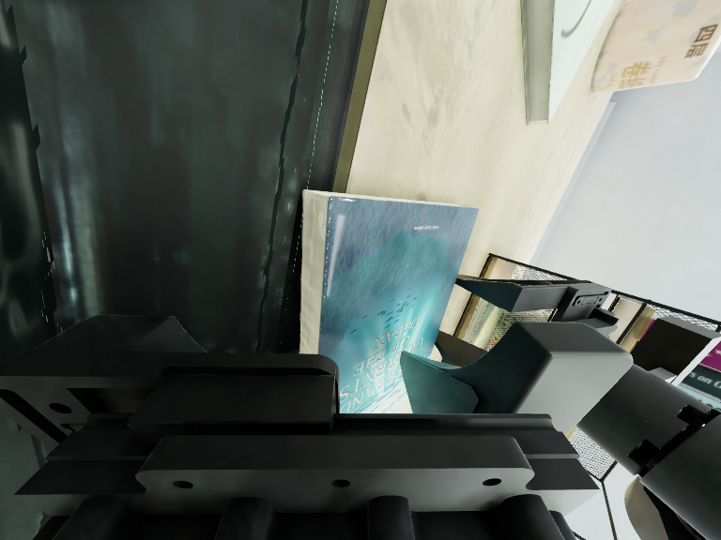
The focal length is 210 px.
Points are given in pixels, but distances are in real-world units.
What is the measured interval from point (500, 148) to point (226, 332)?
0.285 metres

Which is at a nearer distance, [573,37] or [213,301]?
[213,301]

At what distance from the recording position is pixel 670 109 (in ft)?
1.475

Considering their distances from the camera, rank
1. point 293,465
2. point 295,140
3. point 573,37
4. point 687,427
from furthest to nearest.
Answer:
point 573,37 → point 687,427 → point 295,140 → point 293,465

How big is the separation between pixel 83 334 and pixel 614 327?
0.285m

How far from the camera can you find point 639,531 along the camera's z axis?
0.477ft

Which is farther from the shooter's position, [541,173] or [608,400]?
[541,173]

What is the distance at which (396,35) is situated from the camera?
0.100 meters

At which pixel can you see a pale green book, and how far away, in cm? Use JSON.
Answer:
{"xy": [572, 36], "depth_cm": 18.0}

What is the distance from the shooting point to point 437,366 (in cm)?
9.7

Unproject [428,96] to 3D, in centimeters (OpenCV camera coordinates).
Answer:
(4.1, -10.6, 12.7)

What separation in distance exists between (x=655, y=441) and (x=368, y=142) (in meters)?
0.215

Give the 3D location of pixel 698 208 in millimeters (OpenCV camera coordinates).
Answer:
(697, -127, 432)

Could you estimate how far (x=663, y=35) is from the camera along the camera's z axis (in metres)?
0.271

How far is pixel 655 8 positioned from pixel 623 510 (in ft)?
3.243

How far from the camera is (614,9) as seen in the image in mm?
287

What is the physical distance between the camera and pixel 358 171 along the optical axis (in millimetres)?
114

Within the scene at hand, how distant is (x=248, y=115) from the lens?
0.237 ft
